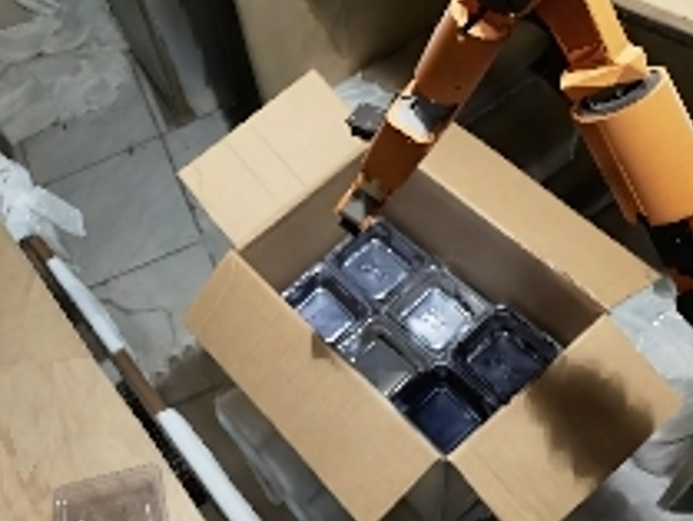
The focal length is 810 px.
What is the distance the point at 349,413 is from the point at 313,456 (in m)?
0.068

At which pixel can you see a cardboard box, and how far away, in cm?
(270, 157), 101.3 cm

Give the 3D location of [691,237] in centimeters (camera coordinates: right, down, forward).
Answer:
(22.5, -1.6, 62.1)

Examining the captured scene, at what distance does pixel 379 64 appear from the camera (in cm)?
195.0

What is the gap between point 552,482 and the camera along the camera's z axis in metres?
0.871

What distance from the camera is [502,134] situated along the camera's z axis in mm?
1933

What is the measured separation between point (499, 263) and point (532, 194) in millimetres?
94

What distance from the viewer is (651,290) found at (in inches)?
71.83

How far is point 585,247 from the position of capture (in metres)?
0.995

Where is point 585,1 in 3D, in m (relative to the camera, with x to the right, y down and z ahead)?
(0.139, -0.159, 0.543)

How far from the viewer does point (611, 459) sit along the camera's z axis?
0.891 metres

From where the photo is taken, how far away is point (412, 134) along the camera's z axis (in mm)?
635

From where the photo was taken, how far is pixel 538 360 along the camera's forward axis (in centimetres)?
104.7
